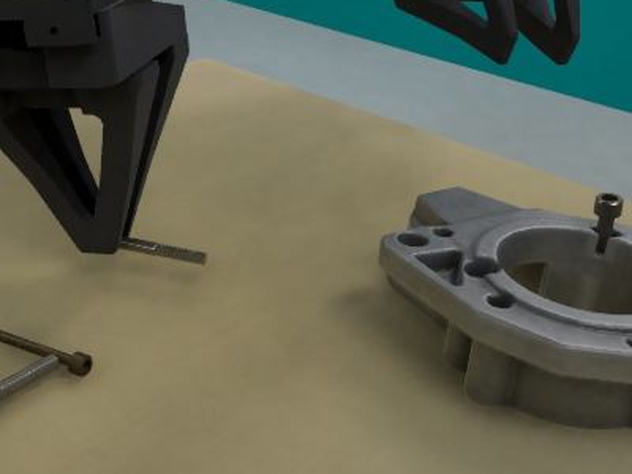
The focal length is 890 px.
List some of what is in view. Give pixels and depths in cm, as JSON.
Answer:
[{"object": "thin dark brown bolt", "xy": [73, 362], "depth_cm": 27.4}, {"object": "grey metal housing", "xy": [553, 346], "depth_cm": 25.3}]

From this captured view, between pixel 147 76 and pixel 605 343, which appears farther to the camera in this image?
pixel 147 76

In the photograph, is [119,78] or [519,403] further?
[519,403]

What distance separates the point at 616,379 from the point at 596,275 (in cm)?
7.1

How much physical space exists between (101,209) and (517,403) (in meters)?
0.15

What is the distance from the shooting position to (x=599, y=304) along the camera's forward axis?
32.1 centimetres

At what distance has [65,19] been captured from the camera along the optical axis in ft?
0.79

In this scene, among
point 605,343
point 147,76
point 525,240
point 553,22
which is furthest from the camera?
point 553,22

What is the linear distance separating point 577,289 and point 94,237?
0.573 ft

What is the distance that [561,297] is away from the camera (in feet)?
1.07

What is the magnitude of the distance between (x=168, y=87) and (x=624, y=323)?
16.6 cm

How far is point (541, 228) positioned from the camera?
31.3cm

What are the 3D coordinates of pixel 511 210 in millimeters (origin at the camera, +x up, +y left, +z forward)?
(10, -71, 328)

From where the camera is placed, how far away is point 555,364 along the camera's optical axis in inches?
10.01

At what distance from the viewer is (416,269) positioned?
0.935 feet

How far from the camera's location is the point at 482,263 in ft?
0.96

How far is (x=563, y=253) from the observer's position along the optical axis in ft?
1.04

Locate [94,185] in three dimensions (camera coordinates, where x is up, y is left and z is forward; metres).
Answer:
(0.019, 0.083, 0.331)
